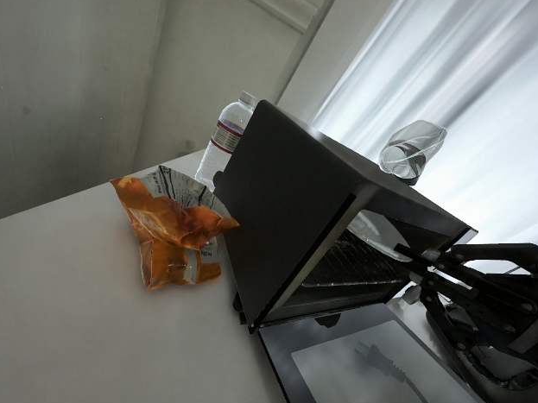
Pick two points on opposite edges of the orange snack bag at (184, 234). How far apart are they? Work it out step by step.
Real span ≈ 14.5 cm
Edge pixels: (162, 165), (201, 283)
Span in pixels = √((201 - 162)² + (283 - 165)²) = 124 px
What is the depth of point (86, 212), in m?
0.237
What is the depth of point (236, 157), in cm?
29.2
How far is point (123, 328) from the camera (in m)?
0.170
